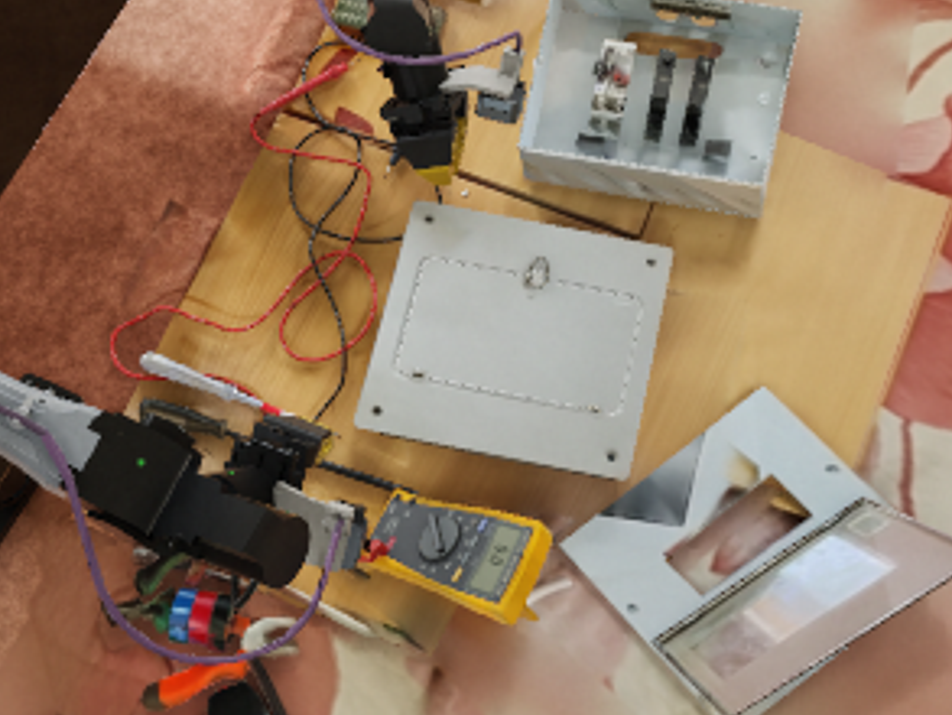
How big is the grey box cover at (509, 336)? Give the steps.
Real span ~ 26.2 cm
Edges: (383, 311), (649, 364)
Span in the image = sqrt((649 - 383)**2 + (364 - 311)**2) = 271 px
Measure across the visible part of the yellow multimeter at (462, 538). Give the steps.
Real span ~ 8.7 cm
Edges: (448, 597), (471, 507)
Span in the image = sqrt((471 - 448)**2 + (597 - 507)**2) = 93 px
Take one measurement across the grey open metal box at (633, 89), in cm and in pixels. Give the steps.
Real span ~ 26.7 cm
Edges: (533, 73), (779, 114)
Span in the image = sqrt((779 - 533)**2 + (114 - 73)**2) = 249 px
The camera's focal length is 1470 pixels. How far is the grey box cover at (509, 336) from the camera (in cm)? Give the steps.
Distance from the camera = focal length * real span / span in the image = 1470 * 26.2 / 271 = 142.1 cm
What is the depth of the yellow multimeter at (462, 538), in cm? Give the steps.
Distance from the camera = focal length * real span / span in the image = 1470 * 8.7 / 93 = 137.5 cm
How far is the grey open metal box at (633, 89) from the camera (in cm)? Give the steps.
Distance from the camera = focal length * real span / span in the image = 1470 * 26.7 / 249 = 157.6 cm
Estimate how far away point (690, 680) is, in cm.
131.3
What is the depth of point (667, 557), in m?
1.399
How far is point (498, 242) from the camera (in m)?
1.455
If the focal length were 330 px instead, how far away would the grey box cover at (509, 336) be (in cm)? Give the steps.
Distance from the camera = focal length * real span / span in the image = 330 * 26.2 / 271 = 31.9 cm
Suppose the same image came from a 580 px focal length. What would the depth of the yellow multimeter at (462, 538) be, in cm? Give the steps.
Distance from the camera = focal length * real span / span in the image = 580 * 8.7 / 93 = 54.3 cm
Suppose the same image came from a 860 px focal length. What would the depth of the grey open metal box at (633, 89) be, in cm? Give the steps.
Distance from the camera = focal length * real span / span in the image = 860 * 26.7 / 249 = 92.2 cm
